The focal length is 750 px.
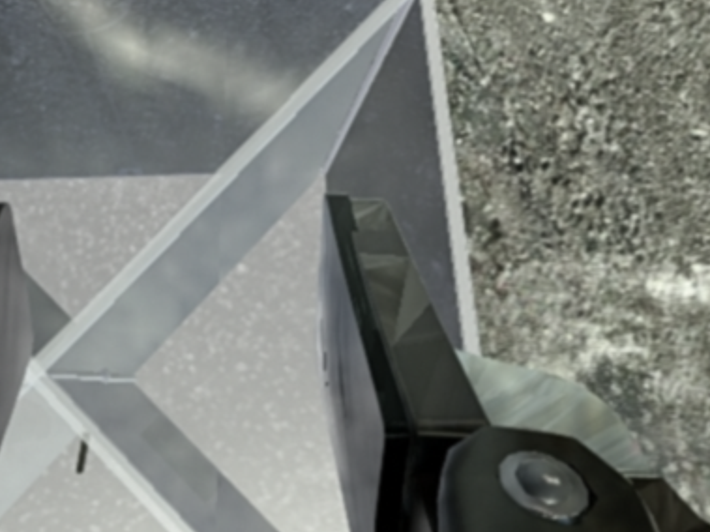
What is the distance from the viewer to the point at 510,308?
0.982ft

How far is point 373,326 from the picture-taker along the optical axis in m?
0.067

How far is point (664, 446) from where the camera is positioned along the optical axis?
0.990 ft

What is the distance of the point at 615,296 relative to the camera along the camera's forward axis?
1.008 feet

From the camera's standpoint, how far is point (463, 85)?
0.310m

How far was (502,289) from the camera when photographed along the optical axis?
0.300 m

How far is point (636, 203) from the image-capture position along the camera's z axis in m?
0.315

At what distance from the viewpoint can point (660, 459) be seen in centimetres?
30.1

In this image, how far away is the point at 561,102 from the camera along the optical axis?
1.037ft
